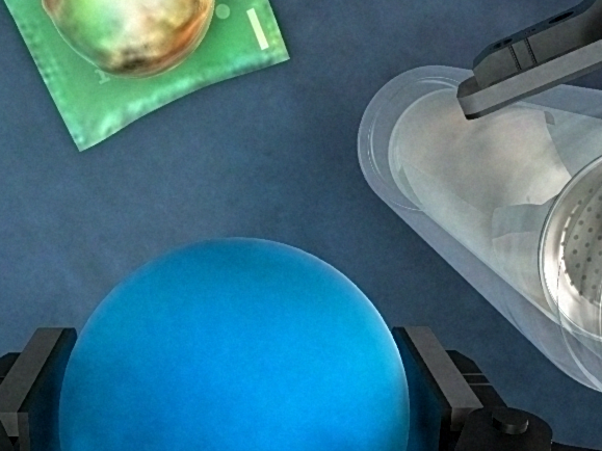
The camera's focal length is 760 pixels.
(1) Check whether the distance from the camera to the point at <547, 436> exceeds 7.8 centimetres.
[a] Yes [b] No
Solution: a
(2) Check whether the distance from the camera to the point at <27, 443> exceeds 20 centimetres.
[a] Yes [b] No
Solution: b
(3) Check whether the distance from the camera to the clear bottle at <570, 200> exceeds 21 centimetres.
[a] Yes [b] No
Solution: b
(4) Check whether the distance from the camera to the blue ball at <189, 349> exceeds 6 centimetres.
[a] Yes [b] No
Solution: a
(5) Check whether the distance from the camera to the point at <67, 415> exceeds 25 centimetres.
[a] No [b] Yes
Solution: a
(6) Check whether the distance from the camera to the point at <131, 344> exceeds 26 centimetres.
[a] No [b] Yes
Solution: a
